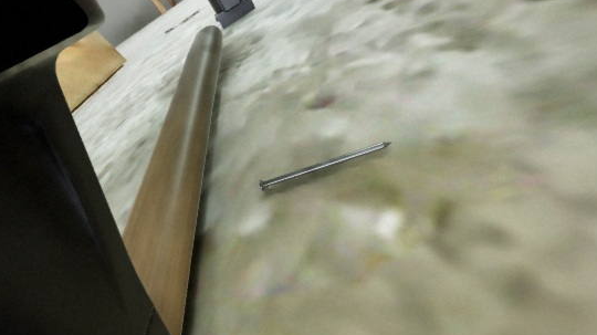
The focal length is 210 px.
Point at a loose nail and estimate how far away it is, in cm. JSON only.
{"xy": [263, 184], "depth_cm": 8.1}
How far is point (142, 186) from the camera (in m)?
0.08
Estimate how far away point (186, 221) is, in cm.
6.9
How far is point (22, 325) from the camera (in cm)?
1.7
